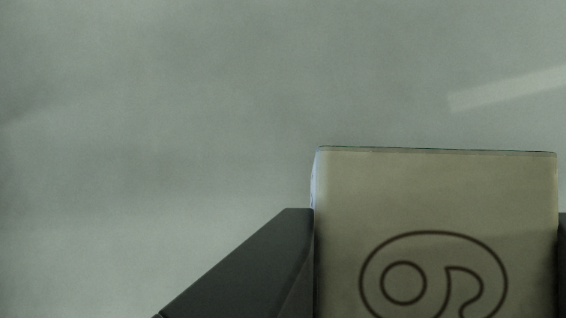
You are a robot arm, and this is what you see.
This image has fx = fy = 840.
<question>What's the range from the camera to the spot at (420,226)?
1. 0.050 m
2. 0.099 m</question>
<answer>2. 0.099 m</answer>
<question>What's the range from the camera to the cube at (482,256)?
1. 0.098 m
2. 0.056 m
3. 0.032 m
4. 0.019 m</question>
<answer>1. 0.098 m</answer>
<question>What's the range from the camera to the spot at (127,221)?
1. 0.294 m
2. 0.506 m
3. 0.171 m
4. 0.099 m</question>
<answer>3. 0.171 m</answer>
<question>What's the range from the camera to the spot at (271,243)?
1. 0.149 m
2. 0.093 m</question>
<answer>2. 0.093 m</answer>
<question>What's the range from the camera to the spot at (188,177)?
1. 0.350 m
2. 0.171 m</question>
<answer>2. 0.171 m</answer>
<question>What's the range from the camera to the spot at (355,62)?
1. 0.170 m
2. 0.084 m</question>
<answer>1. 0.170 m</answer>
